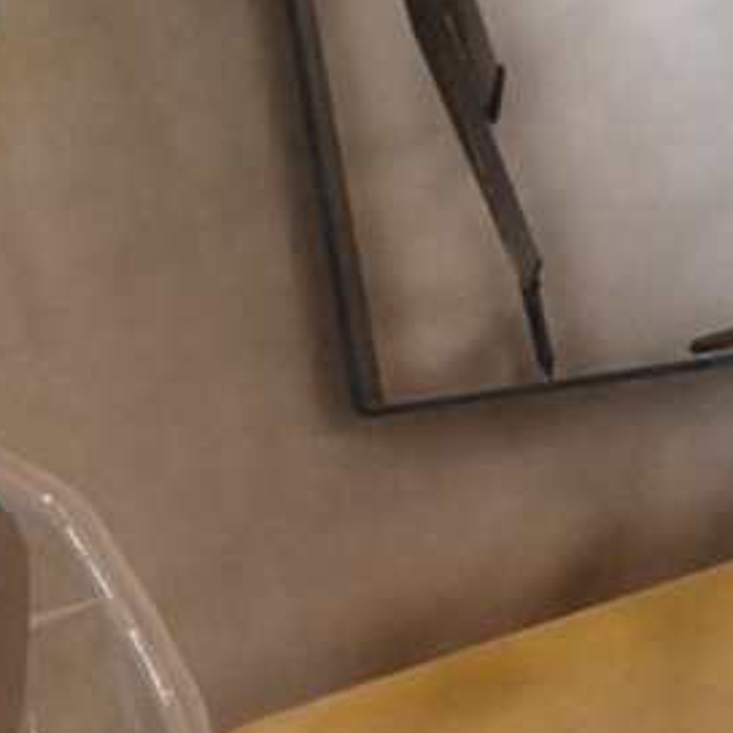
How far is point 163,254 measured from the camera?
15.9cm

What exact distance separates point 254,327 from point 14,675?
65mm

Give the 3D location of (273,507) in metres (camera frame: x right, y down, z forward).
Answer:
(-0.016, 0.023, 0.154)

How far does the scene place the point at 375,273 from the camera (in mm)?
154

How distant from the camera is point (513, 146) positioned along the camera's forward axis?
0.496ft

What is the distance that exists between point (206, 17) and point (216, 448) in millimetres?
80

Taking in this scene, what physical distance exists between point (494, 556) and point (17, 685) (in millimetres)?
72

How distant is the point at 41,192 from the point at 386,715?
0.113 m

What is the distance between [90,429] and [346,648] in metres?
0.057

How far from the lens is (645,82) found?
0.488ft

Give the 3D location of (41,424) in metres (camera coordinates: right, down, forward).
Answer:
(-0.058, 0.009, 0.160)

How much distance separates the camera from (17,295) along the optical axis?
0.162 m

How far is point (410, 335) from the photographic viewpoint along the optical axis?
152mm

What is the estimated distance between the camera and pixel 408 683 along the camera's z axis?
0.345ft

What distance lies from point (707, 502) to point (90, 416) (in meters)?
0.104

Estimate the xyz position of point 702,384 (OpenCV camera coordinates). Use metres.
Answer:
(0.054, 0.002, 0.146)

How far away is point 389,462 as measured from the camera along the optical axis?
0.152 metres

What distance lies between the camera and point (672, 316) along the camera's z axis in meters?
0.147
